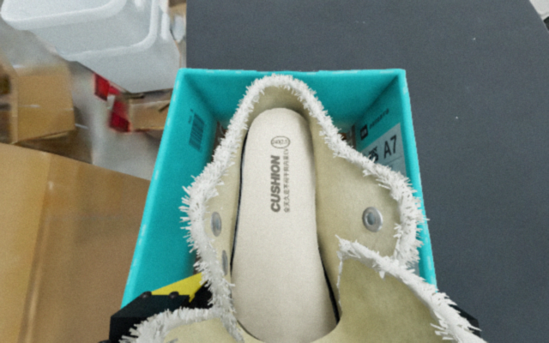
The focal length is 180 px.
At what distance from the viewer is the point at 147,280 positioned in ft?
0.47

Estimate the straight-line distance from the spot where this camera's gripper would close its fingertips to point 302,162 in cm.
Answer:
9.4

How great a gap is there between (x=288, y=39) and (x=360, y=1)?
0.601 ft

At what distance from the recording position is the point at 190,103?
0.19 metres

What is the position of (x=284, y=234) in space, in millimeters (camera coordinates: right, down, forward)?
(8, 52, 147)

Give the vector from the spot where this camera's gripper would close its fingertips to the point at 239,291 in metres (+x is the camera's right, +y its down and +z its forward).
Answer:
(-0.033, 0.028, 0.037)

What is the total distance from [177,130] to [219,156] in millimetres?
99

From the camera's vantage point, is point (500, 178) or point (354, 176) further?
point (500, 178)

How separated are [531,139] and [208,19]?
64.2 cm

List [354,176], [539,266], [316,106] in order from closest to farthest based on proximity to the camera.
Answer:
1. [354,176]
2. [316,106]
3. [539,266]

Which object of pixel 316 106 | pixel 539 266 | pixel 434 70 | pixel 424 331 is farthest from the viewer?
pixel 434 70

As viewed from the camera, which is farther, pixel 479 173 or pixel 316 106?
pixel 479 173

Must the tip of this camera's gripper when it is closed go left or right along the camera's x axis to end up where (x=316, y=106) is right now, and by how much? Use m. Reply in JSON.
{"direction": "right", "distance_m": 0.026}

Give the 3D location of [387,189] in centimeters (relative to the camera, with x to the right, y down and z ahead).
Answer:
(4.7, 0.8, 7.4)

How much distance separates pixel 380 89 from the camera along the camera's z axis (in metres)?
0.18

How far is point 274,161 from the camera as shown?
158 mm

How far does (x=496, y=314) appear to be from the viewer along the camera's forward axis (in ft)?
0.77

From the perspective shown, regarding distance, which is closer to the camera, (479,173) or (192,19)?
(479,173)

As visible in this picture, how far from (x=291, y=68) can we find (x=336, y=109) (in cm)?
18.8

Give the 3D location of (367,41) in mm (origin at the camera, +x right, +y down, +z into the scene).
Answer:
(186, -260, 357)

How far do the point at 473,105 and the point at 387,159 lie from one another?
0.29 metres

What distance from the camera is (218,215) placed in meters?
0.08

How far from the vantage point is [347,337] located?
7.0 cm

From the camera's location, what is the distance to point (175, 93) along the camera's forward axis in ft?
0.56

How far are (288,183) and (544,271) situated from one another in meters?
0.39

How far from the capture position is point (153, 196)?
0.15 metres

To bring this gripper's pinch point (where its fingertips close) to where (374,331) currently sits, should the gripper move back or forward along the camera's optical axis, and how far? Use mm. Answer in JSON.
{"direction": "back", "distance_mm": 49}
